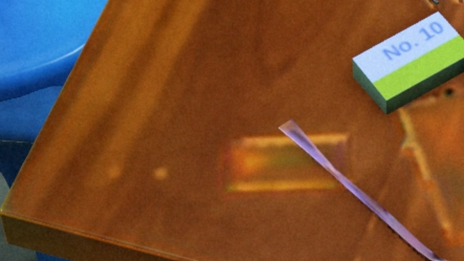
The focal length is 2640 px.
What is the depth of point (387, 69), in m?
1.303
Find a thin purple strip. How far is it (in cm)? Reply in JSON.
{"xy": [307, 146], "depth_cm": 128.7}
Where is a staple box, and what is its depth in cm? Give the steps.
Location: (389, 84)
Edges: (364, 89), (460, 36)
Size in the image = sqrt((460 - 364)^2 + (89 - 36)^2) = 110 px
Physical size: about 5.5 cm
Depth = focal length * physical size / size in the image = 2640 * 5.5 / 110 = 132.0 cm
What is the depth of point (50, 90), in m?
1.800
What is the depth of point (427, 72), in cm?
130.1
